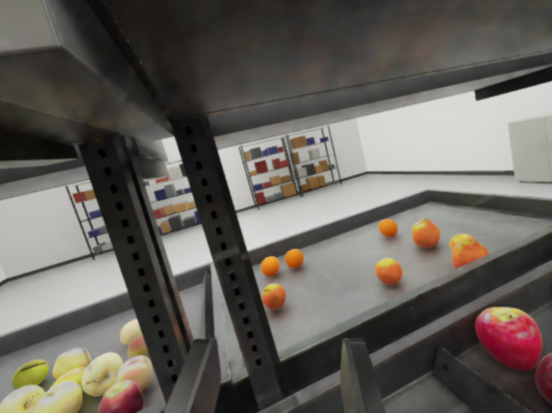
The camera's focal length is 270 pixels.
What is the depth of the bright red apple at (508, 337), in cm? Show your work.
True size ≈ 9.3 cm
Edges: (493, 356), (528, 315)
Size in pixels = sqrt((528 - 493)^2 + (356 - 315)^2) = 54 px
Distance = focal length * true size / size in pixels = 270 * 9.3 / 54 = 46.5 cm
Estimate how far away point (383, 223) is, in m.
1.149
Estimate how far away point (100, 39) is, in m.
0.107
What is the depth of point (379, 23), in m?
0.199
